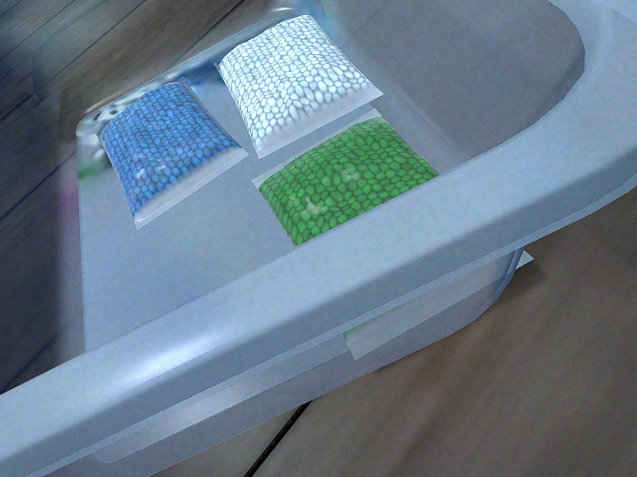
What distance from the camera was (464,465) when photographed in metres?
0.086

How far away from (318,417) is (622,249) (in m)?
0.080

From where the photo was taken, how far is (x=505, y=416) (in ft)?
0.292

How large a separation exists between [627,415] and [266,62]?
146mm

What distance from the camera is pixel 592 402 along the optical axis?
0.087 metres

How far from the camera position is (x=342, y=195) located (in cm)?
11.3

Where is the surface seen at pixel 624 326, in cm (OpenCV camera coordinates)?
(6.3, 1.8, 9.4)

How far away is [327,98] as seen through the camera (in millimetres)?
146

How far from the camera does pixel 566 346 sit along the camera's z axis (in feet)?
0.308

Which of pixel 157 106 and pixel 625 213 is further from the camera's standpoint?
pixel 157 106

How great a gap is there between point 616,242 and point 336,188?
0.066 metres

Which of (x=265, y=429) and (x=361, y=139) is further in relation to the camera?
(x=361, y=139)

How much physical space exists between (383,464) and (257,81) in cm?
12.8

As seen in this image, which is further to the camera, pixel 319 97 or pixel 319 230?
pixel 319 97

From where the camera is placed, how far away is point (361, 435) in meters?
0.093

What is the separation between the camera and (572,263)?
0.104 meters

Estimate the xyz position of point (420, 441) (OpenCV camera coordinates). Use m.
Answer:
(0.021, 0.043, 0.090)
